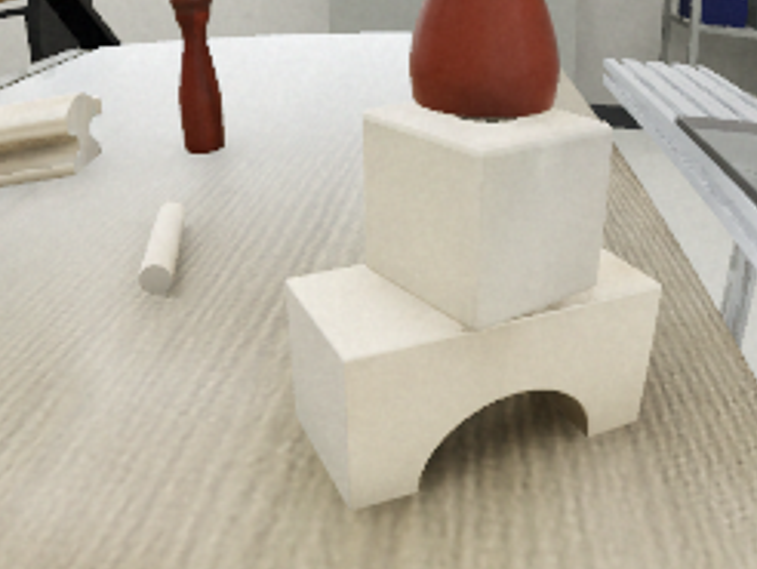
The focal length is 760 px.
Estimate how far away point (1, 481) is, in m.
0.13
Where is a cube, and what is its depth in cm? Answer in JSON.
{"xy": [466, 198], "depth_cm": 10.4}
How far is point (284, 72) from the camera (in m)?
0.47
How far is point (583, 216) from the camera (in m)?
0.11
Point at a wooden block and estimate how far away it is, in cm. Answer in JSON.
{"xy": [398, 373], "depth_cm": 11.3}
